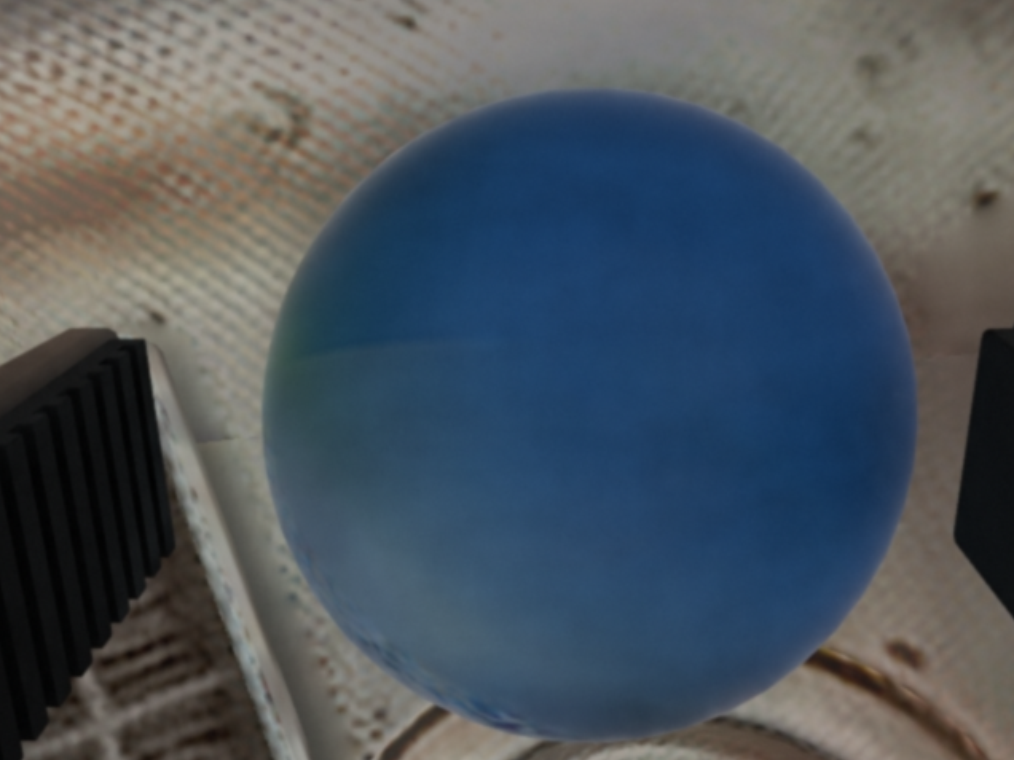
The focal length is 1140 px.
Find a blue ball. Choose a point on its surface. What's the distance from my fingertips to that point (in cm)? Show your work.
Where the fingertips would meet: pixel (558, 401), depth ≈ 11.4 cm
Blue ball: pixel (477, 443), depth ≈ 9.4 cm
Forward = object depth - fingertip depth = 9.4 - 11.4 = -2.0 cm
Right of the fingertips ≈ -0.8 cm
Down from the fingertips ≈ 0.5 cm
Total distance = √(forward² + right² + down²) = √((-2.0)² + (-0.8)² + 0.5²) = 2.2 cm
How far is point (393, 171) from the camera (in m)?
0.11
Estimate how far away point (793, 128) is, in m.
0.16
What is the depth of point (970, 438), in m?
0.10
